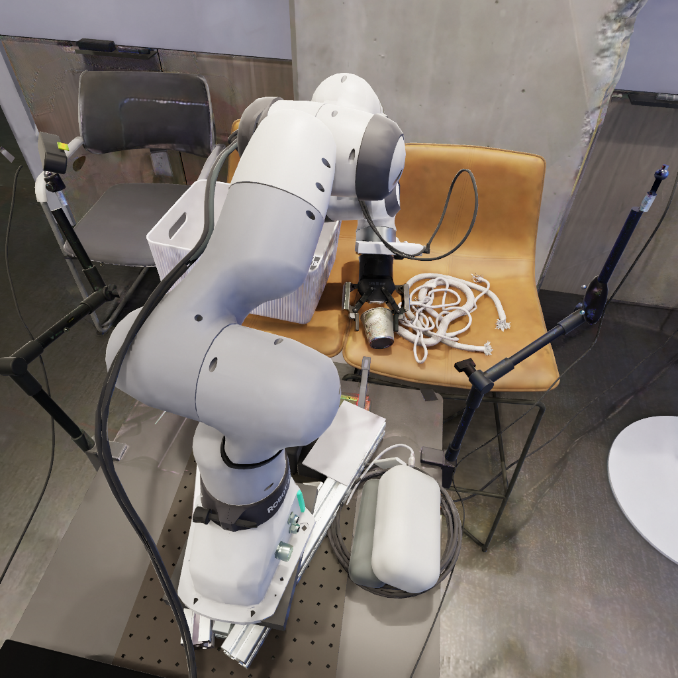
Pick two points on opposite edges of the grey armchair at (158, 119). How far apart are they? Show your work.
True size ~ 50.2 cm
Edges: (78, 107), (215, 129)
Size in the image = sqrt((215 - 78)**2 + (129 - 107)**2) = 139 px
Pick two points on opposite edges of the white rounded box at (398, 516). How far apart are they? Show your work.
True size ~ 12.7 cm
Edges: (358, 512), (440, 522)
Size in the image = sqrt((440 - 358)**2 + (522 - 512)**2) = 83 px
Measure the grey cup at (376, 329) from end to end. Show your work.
True size ~ 8.9 cm
Edges: (375, 307), (378, 348)
Size in the image = sqrt((378 - 375)**2 + (348 - 307)**2) = 41 px
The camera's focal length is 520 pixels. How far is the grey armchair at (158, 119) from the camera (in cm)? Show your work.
Distance from the camera = focal length * true size / size in the image = 520 * 50.2 / 139 = 187.8 cm
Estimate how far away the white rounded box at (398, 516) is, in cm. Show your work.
Distance from the camera = focal length * true size / size in the image = 520 * 12.7 / 83 = 79.6 cm
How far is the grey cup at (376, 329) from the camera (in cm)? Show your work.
Distance from the camera = focal length * true size / size in the image = 520 * 8.9 / 41 = 112.9 cm
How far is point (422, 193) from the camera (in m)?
1.286
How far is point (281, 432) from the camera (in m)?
0.500
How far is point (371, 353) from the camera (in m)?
1.121
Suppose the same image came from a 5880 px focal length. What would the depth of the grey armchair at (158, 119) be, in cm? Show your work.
Distance from the camera = focal length * true size / size in the image = 5880 * 50.2 / 139 = 2123.6 cm
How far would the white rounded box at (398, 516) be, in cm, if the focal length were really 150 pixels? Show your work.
Distance from the camera = focal length * true size / size in the image = 150 * 12.7 / 83 = 23.0 cm
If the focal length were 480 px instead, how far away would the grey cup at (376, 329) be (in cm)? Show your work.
Distance from the camera = focal length * true size / size in the image = 480 * 8.9 / 41 = 104.2 cm
